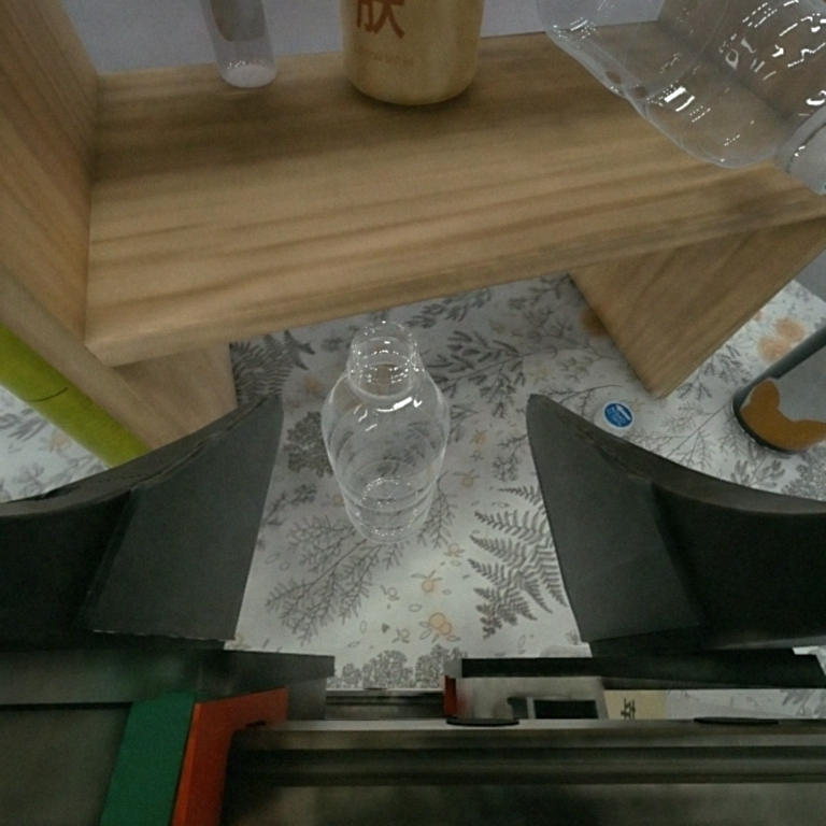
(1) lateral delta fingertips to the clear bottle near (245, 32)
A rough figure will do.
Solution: Left by 8 centimeters
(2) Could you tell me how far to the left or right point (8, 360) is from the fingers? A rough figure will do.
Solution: Left by 20 centimeters
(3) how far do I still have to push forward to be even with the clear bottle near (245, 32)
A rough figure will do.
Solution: 20 centimeters
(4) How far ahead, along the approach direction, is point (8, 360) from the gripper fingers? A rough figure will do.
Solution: 5 centimeters
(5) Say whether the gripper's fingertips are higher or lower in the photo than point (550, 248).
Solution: Lower
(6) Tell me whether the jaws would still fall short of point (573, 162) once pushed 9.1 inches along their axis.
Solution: Nope
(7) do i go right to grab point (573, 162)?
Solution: Yep
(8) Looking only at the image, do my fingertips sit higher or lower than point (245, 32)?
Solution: Lower
